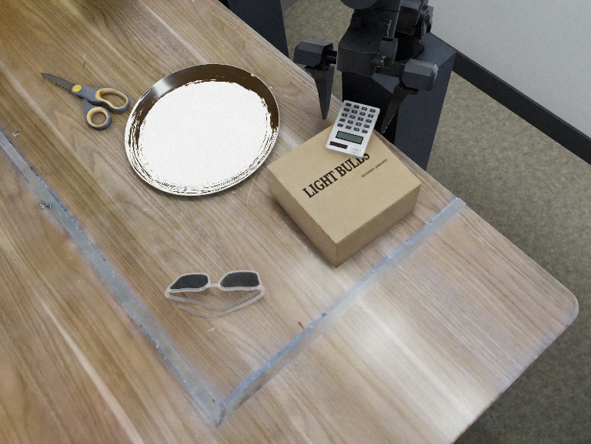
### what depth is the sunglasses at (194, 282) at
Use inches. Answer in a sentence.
Looking through the camera, the sunglasses at (194, 282) is about 29.0 inches away.

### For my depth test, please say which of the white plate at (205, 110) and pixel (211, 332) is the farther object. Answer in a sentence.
Depth comparison of the white plate at (205, 110) and pixel (211, 332): the farther is the white plate at (205, 110).

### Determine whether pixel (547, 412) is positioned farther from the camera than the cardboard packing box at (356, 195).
yep

